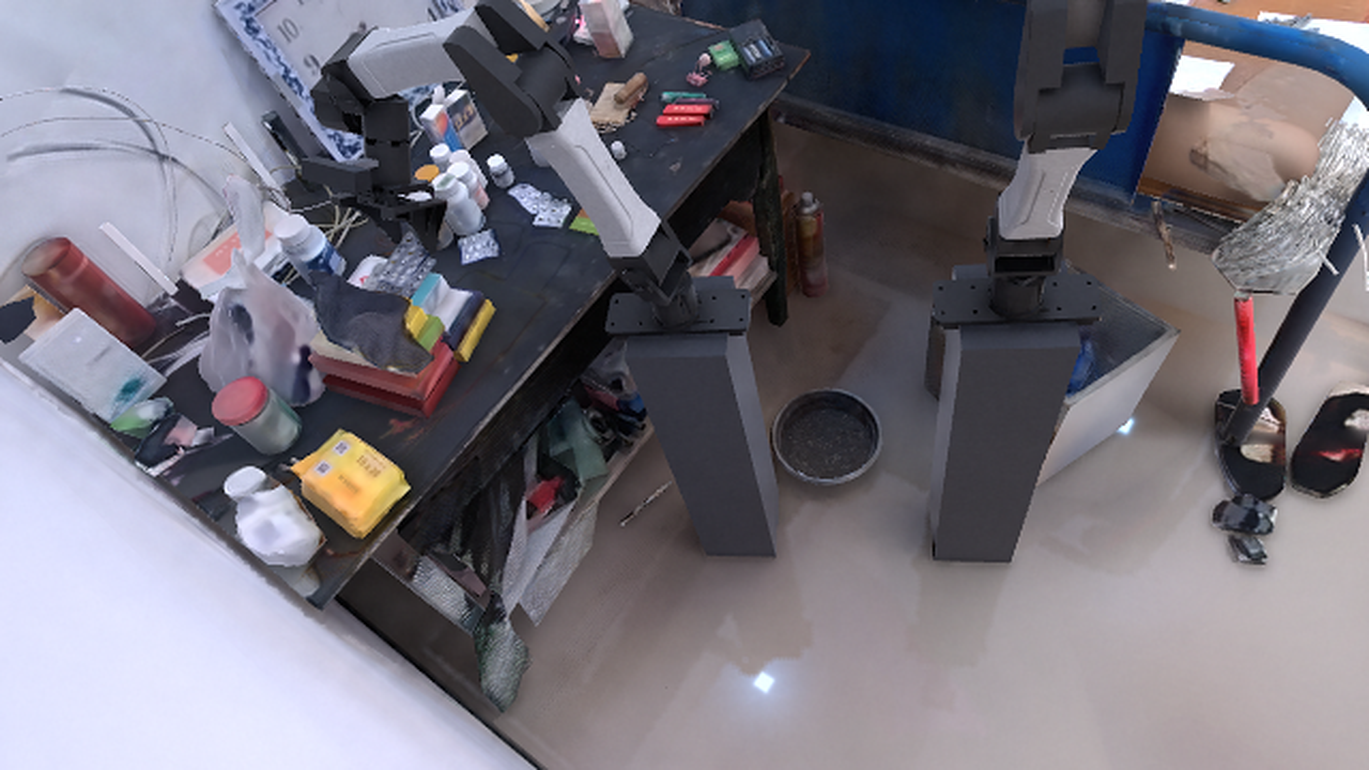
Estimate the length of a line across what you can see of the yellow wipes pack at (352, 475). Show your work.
Real size ~ 10.1 cm
Edges: (320, 510), (376, 450)
Size in pixels = sqrt((376 - 320)**2 + (510 - 450)**2) = 82 px
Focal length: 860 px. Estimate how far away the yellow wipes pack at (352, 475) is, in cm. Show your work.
Distance = focal length * real size / size in pixels = 860 * 10.1 / 82 = 105.9 cm
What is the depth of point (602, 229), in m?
1.057
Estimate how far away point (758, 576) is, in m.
1.696
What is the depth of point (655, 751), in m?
1.549
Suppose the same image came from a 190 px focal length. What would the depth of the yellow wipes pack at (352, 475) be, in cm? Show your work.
Distance = focal length * real size / size in pixels = 190 * 10.1 / 82 = 23.4 cm
